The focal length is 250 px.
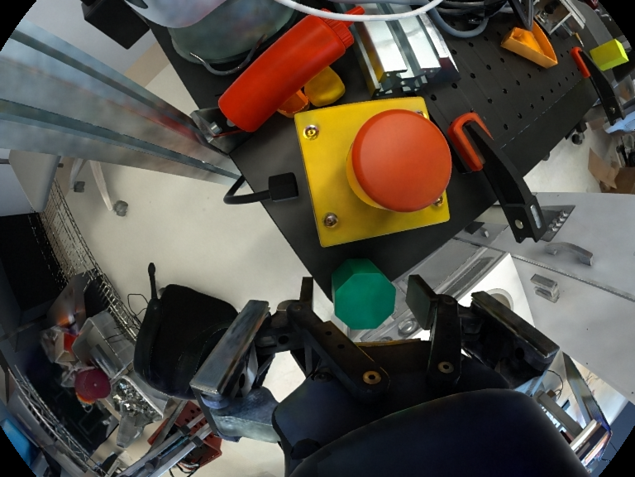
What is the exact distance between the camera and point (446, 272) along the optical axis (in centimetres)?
61.1

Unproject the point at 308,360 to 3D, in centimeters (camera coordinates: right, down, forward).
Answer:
(-0.4, 5.2, 10.0)

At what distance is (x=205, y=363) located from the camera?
7.4 cm

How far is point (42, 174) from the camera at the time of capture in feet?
1.399

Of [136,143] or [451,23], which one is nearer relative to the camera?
[136,143]

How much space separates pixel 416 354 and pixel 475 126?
15.4 cm

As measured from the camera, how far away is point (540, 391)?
0.993 m

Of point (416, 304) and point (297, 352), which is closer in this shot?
point (297, 352)

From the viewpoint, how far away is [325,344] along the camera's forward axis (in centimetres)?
8.5

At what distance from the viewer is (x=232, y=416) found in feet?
0.212

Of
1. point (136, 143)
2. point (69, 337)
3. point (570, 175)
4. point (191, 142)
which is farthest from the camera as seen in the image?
point (570, 175)

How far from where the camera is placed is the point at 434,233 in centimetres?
18.3

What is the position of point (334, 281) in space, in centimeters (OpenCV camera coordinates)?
(1.1, 2.8, 16.6)

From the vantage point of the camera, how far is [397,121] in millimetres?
76

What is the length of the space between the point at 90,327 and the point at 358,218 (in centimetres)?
136.4

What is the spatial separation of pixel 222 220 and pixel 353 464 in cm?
94.5

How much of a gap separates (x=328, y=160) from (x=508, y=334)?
12.1 cm
